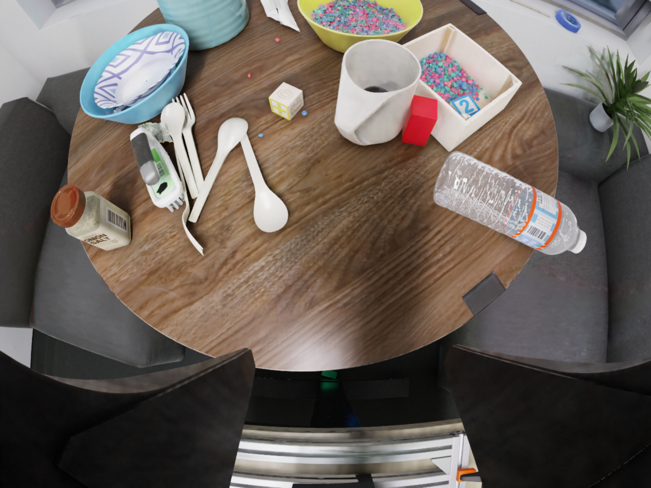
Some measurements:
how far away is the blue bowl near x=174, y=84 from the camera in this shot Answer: 35.5 cm
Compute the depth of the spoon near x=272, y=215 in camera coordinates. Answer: 35.5 cm
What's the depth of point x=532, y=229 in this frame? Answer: 29.7 cm
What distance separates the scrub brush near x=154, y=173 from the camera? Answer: 30.2 cm
